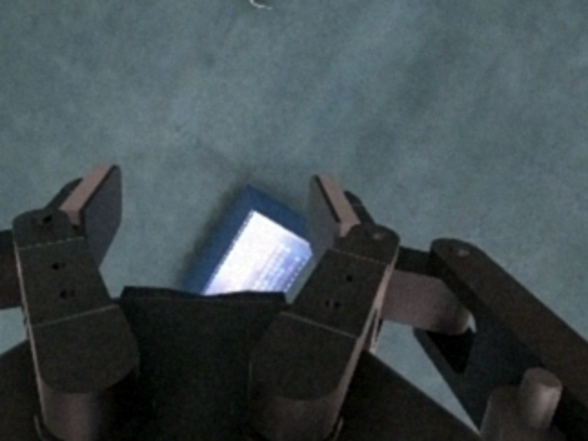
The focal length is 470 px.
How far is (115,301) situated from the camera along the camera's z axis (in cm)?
8.4

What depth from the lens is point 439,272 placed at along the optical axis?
4.34 inches

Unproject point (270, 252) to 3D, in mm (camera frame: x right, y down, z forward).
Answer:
(-16, 16, 285)

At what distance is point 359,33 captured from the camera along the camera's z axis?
0.893ft

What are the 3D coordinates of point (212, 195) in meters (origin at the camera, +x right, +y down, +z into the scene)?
(-0.056, -0.019, 0.306)

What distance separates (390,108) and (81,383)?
0.271m

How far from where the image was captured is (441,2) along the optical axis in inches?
10.66

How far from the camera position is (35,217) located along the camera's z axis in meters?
0.101

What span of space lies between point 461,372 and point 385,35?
8.74 inches

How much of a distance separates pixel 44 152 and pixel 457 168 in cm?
26.9

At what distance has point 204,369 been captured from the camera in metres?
0.072

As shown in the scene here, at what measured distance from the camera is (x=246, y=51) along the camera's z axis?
267 millimetres

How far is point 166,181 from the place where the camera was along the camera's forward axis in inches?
11.71

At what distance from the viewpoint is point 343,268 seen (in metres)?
0.091

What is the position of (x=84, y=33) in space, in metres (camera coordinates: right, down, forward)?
(-0.122, -0.110, 0.250)
